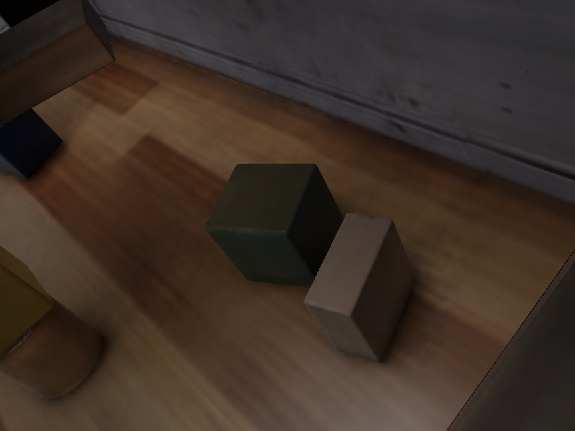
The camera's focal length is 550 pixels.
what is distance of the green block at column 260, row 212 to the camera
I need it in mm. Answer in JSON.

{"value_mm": 162}

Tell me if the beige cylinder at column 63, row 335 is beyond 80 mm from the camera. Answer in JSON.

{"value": true}

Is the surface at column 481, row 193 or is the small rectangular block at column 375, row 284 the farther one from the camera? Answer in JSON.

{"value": "surface at column 481, row 193"}

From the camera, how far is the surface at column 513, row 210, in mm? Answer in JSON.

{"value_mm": 166}

